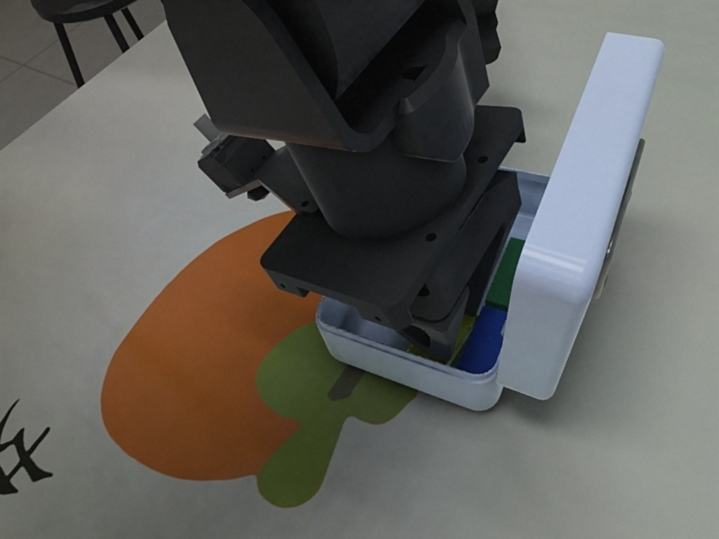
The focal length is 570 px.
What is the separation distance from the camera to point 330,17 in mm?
131

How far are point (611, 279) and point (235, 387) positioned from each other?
209 mm

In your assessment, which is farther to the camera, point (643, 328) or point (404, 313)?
point (643, 328)

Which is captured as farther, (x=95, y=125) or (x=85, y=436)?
(x=95, y=125)

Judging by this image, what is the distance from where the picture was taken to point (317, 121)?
146 mm

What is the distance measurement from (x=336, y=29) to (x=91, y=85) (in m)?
0.46

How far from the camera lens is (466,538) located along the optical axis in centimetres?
24.2

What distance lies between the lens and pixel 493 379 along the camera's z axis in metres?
0.24

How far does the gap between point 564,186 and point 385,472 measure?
15.7 cm

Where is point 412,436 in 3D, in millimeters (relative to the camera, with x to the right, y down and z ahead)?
(25, 80, 272)

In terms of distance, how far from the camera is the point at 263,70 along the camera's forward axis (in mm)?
142

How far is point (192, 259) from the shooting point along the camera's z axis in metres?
0.36

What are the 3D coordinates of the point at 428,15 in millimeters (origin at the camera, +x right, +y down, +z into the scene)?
(22, -82, 183)

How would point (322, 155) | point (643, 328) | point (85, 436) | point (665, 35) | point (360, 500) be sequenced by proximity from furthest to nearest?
point (665, 35), point (85, 436), point (643, 328), point (360, 500), point (322, 155)

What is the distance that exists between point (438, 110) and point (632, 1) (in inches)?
14.64

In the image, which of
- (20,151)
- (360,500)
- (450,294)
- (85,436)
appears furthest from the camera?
(20,151)

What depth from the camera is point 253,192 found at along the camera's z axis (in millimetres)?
269

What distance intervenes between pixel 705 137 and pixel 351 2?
0.30 metres

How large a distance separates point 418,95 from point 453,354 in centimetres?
15.4

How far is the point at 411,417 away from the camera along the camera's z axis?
0.28 meters

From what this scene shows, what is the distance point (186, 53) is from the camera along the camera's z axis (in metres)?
0.15

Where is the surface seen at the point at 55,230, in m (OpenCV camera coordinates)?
(-0.217, -0.028, 0.404)

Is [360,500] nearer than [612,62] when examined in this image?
No
